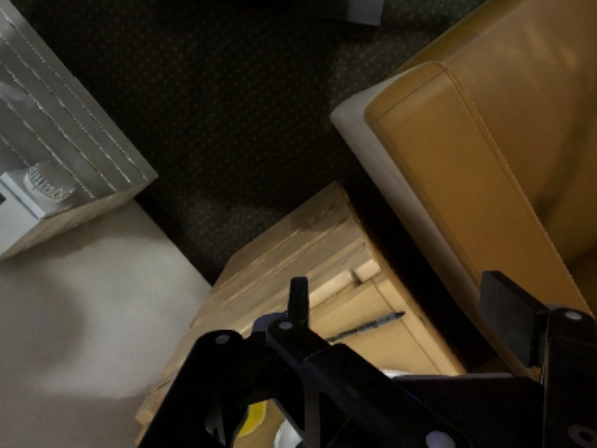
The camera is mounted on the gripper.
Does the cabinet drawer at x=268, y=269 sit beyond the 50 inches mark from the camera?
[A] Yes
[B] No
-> [B]
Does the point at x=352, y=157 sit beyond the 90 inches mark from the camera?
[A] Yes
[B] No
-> [B]
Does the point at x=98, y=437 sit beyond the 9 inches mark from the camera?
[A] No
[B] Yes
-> [B]
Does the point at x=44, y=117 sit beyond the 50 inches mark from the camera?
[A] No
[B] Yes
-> [A]
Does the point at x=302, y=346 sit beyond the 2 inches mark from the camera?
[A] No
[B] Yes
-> [B]
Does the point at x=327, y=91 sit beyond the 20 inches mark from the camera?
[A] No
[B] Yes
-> [B]
